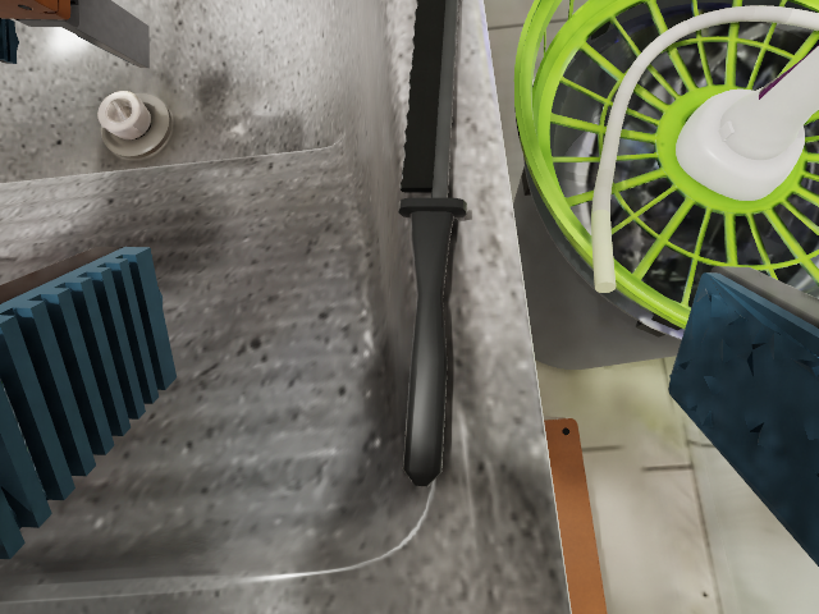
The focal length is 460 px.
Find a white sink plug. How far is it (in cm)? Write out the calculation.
Pixel: (131, 118)
Endpoints: (108, 131), (140, 99)
Size in pixels = √((140 - 108)² + (131 - 99)²) = 45 px
True size ≈ 3.5 cm
Depth = focal length · true size / size in pixels = 460 · 3.5 / 45 = 35.8 cm
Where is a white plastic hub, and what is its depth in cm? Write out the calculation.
Pixel: (721, 147)
Endpoints: (741, 89), (785, 178)
Size in pixels = √((785 - 741)² + (178 - 89)²) = 99 px
True size ≈ 9.5 cm
Depth = focal length · true size / size in pixels = 460 · 9.5 / 99 = 44.1 cm
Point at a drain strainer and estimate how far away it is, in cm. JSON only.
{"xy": [160, 118], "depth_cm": 37.4}
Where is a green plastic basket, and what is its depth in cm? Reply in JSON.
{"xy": [663, 146], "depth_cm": 45.7}
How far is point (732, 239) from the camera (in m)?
0.43
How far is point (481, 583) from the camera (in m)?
0.13
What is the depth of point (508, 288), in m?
0.15
